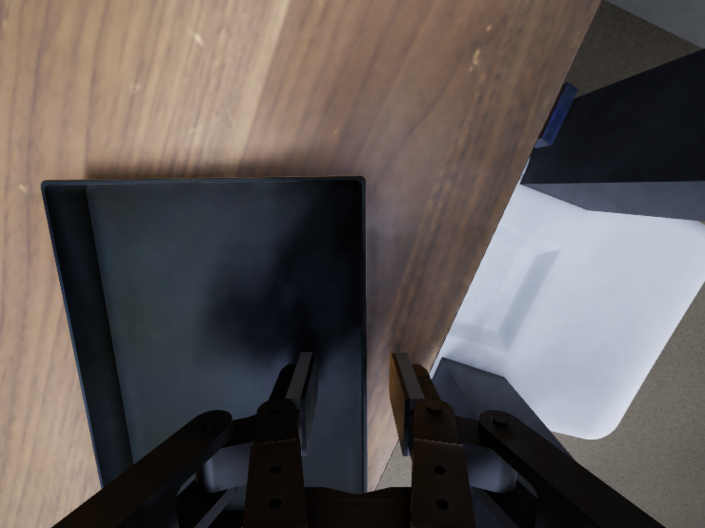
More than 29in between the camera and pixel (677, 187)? no
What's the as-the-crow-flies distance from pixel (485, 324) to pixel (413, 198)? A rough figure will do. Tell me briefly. It's about 26in.
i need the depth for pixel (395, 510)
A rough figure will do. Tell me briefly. I'd say 3in.
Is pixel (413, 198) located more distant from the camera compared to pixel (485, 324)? no
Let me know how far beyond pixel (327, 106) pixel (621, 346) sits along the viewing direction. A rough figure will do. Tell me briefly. Pixel (621, 346) is farther by 23in.
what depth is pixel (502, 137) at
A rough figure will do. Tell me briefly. I'd estimate 6in.
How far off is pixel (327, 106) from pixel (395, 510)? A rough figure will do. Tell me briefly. They're about 5in apart.
